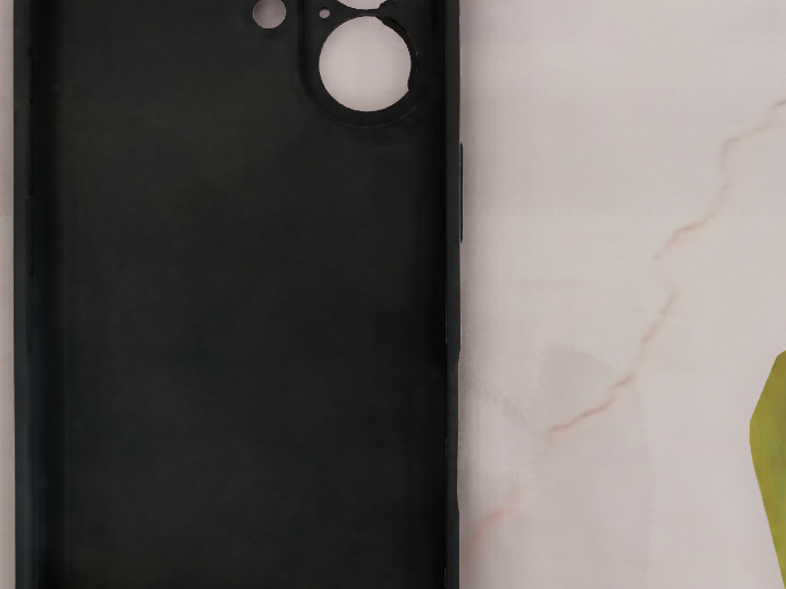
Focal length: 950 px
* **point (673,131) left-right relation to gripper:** Right.
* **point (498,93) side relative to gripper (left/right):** Right.
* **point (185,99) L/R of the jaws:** Left.
